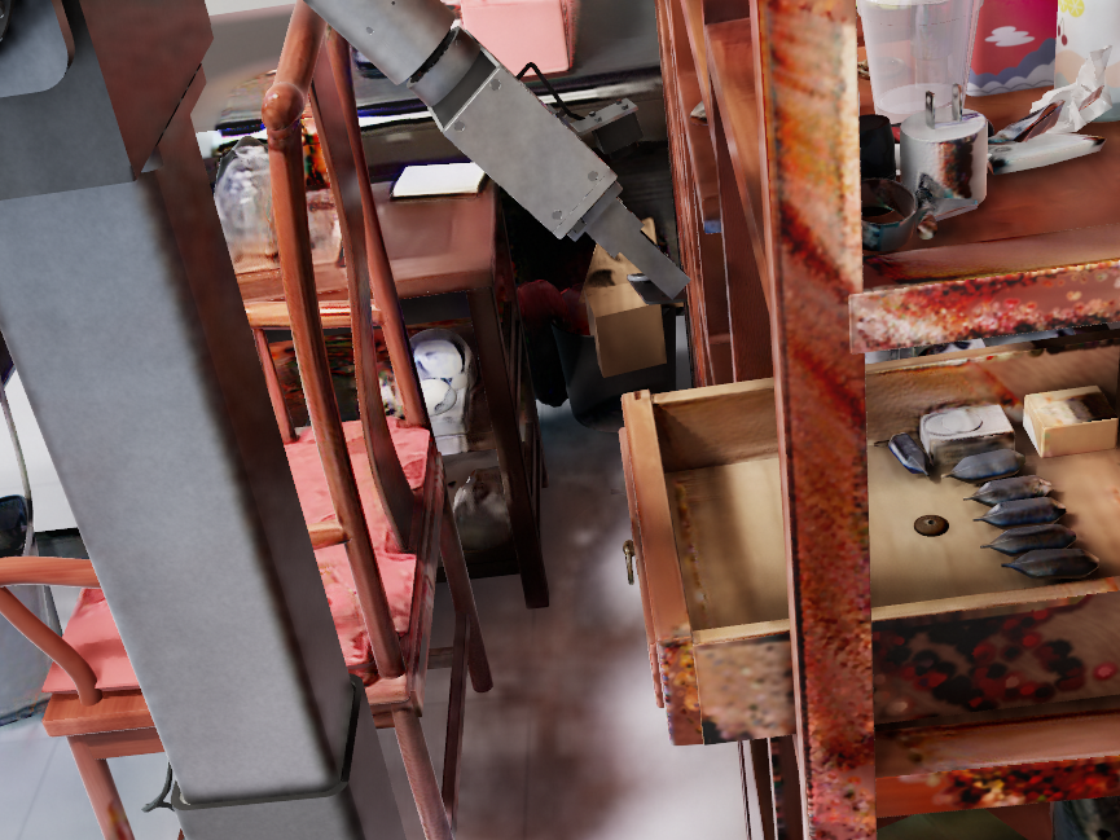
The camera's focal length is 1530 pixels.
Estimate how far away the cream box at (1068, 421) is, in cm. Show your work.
Physical span ≈ 5.5 cm
Opposite edges: (1024, 428), (1117, 415)
Span in pixels = sqrt((1117 - 1024)^2 + (428 - 415)^2) = 94 px
Distance from the camera = focal length * physical span / span in pixels = 1530 * 5.5 / 94 = 89.5 cm
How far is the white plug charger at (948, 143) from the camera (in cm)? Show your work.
Physical span ≈ 3.5 cm
Opposite edges: (900, 143), (987, 143)
Span in pixels = 987 - 900 = 87 px
Distance from the camera = focal length * physical span / span in pixels = 1530 * 3.5 / 87 = 61.6 cm
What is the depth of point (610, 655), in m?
2.522
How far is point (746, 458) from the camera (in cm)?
94.9
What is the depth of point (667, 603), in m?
0.763
